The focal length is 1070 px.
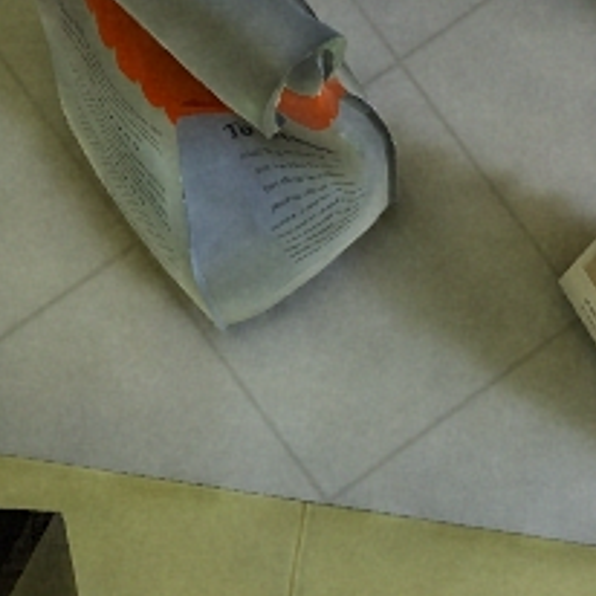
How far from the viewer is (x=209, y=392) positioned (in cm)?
36.3

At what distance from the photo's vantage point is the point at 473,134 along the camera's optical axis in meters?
0.368

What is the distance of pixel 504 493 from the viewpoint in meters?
0.348

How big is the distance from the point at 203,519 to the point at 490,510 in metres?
0.094

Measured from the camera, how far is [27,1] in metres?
0.390

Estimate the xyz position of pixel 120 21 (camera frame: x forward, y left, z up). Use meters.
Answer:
(0.266, 0.041, 0.065)

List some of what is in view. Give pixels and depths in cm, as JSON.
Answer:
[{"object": "silver bag", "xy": [166, 30], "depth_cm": 21.4}]

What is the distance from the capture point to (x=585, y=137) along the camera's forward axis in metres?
0.364

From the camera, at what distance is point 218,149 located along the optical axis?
29.4 cm

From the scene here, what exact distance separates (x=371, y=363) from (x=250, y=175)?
8.9 cm

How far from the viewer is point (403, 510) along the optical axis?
350 millimetres

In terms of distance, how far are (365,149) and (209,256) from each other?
5.7 cm

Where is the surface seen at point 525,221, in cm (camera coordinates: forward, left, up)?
(36.2, -7.7, 2.6)

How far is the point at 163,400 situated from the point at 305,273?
6.6cm

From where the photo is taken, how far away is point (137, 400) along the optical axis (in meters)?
0.365
